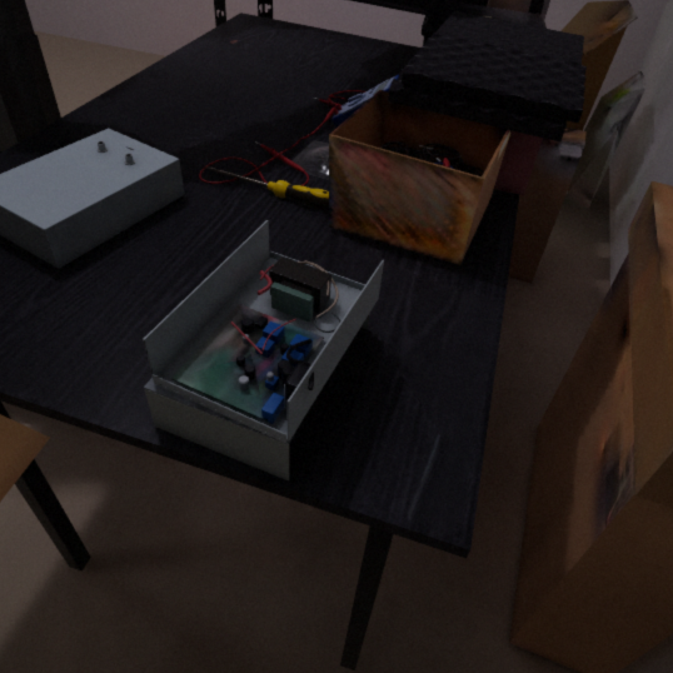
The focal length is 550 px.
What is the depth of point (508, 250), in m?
0.780
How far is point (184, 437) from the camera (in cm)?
51.1
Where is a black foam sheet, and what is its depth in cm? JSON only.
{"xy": [546, 74], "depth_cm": 82.1}
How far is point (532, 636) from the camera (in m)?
1.036
